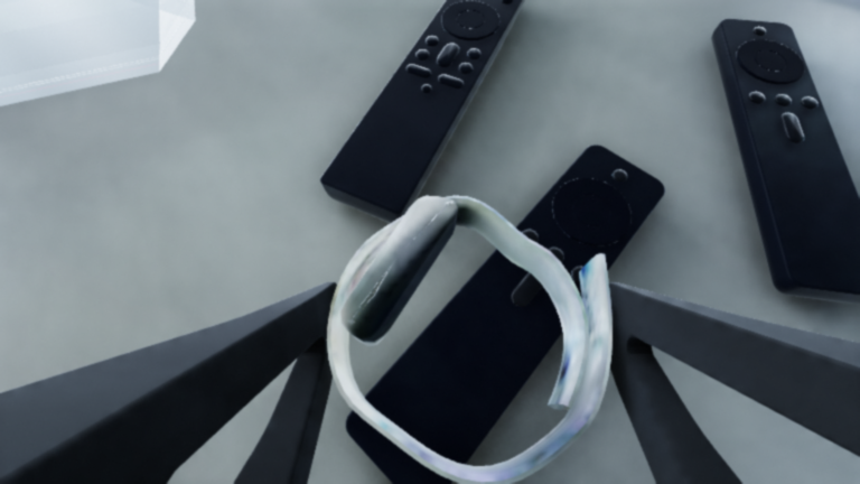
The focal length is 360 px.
Operator: What forward distance along the tool axis separates the fingertips from the black remote control at x=783, y=127? (in centimeters)
Robot: Approximately 8.8cm
Operator: In the wrist image, what vertical offset does the black remote control at x=783, y=127 have from the end effector's pointing axis? (in centimeters)
Robot: Up 3.3cm
Operator: Does reaching the black remote control at x=783, y=127 mean moving the hand left or right?
Robot: Right
